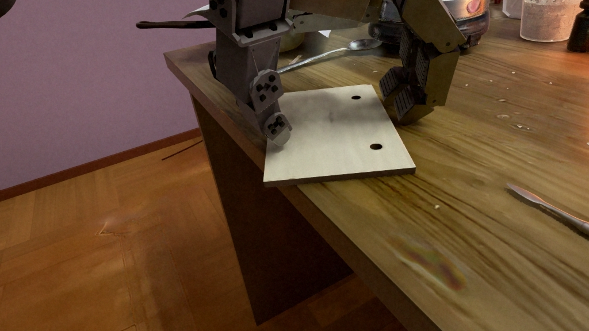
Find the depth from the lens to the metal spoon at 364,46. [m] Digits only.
0.492
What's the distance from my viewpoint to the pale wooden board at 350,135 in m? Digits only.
0.285
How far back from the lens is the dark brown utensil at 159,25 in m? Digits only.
0.494
